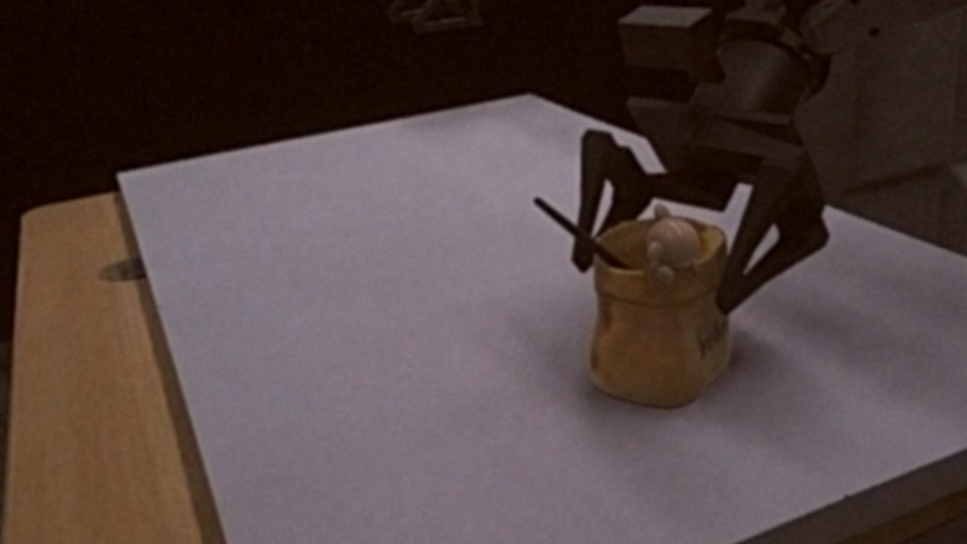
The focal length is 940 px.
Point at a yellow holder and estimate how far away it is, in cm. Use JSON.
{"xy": [671, 293], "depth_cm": 46.9}
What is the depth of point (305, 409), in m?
0.52
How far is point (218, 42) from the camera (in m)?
1.83
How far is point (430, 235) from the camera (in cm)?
75.9
